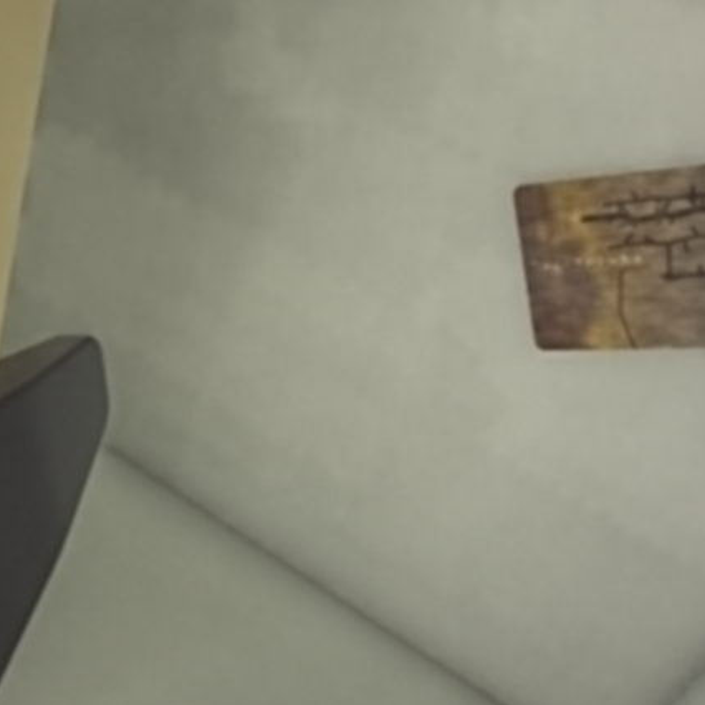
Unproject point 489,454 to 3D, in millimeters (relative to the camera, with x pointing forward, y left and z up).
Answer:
(243, -47, -30)

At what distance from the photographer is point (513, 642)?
0.907 feet

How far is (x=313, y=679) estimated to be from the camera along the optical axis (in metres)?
0.274

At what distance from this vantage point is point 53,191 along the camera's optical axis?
0.265 metres

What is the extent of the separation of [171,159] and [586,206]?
144 mm

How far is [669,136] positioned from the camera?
0.174 metres

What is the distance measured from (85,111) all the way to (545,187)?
170 millimetres

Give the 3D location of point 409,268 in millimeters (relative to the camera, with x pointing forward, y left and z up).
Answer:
(222, -19, 31)

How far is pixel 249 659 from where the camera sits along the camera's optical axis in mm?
271

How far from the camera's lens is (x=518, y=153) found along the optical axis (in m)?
0.191

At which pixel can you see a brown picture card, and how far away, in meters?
[581,239], 0.194 meters

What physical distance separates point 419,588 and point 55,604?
0.131 m

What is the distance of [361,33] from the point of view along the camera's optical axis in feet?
0.627

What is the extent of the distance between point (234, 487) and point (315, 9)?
0.193 metres

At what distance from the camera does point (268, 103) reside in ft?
0.699
